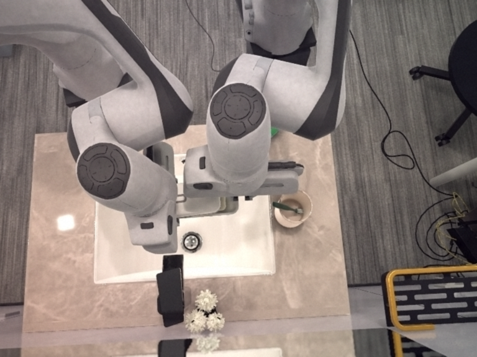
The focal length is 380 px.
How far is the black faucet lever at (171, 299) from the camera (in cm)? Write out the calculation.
Physical size: about 10.4 cm
Opposite edges: (167, 270), (176, 324)
Apparent size = sqrt((176 - 167)^2 + (324 - 270)^2) = 55 px
Depth = focal length * physical size / apparent size = 380 * 10.4 / 55 = 71.9 cm
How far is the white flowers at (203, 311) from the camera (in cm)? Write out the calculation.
Physical size: about 7.3 cm
Opposite edges: (202, 290), (205, 327)
Apparent size = sqrt((205 - 202)^2 + (327 - 290)^2) = 37 px
Depth = focal length * physical size / apparent size = 380 * 7.3 / 37 = 75.0 cm
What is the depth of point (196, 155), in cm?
60.3
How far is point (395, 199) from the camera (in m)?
1.762
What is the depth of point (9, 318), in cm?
120.5
